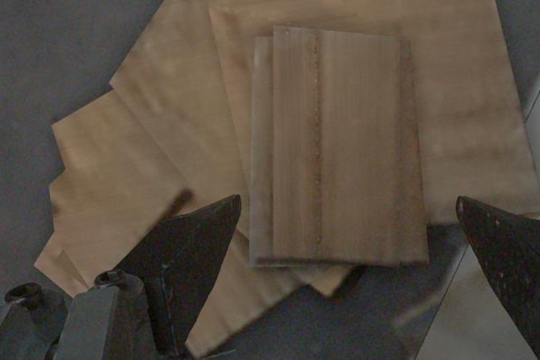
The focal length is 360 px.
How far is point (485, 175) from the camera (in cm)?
18.1
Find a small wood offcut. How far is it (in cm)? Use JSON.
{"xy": [351, 76], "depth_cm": 17.8}
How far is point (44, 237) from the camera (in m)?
0.20
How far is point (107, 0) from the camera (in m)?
0.20
